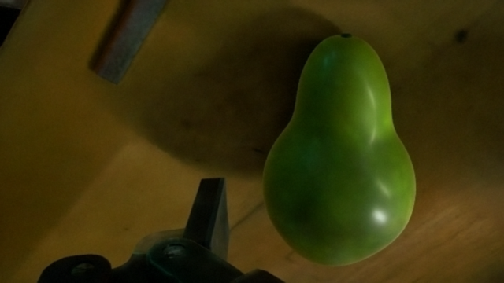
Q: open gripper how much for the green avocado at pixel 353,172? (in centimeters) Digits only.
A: 5.5
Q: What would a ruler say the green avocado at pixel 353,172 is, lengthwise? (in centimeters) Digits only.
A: 8.0
